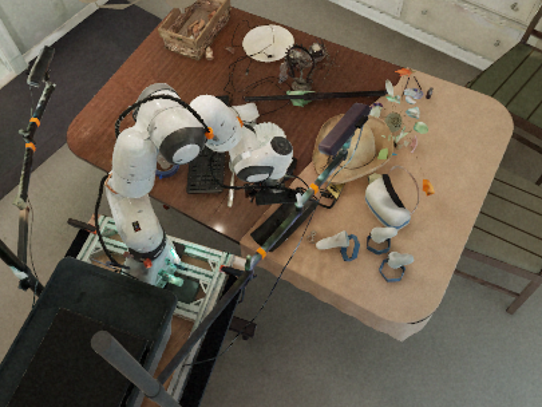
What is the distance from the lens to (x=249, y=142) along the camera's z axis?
5.148 feet

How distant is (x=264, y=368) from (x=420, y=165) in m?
1.13

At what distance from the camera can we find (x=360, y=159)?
188.3cm

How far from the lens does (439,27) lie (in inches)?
124.55

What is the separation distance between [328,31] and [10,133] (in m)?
2.09

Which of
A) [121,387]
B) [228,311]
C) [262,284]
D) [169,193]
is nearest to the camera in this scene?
[121,387]

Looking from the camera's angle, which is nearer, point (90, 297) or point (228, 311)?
point (90, 297)

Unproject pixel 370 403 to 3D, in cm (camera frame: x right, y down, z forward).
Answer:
(41.2, 84.1, 233.4)

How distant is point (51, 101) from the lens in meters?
3.15

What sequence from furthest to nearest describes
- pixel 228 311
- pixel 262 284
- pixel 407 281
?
pixel 262 284, pixel 407 281, pixel 228 311

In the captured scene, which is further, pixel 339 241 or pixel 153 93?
pixel 339 241

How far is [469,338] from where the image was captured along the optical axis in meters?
2.46

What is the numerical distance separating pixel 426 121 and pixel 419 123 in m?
0.15

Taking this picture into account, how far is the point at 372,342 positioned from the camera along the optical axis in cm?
245.5

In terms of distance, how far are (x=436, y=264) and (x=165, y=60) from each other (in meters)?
1.39

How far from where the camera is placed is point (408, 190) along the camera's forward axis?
1.93 m

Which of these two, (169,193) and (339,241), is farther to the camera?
(169,193)

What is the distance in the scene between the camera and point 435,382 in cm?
237.5

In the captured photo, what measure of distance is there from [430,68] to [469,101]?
3.897ft

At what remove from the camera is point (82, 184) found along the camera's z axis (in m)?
2.87

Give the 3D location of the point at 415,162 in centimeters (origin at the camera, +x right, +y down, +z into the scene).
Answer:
(52.8, -15.3, 198.9)

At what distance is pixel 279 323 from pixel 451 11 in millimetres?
1992

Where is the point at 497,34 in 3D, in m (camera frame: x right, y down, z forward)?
(1.239, -0.936, 2.968)
